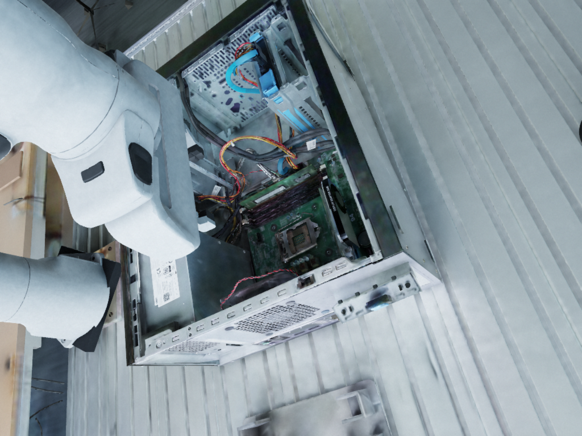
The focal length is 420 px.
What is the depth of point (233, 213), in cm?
67.5
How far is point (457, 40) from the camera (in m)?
0.60
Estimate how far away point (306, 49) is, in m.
0.51
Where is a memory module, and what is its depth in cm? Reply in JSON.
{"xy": [262, 195], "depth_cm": 64.0}
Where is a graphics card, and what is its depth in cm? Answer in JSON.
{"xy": [341, 228], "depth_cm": 50.3}
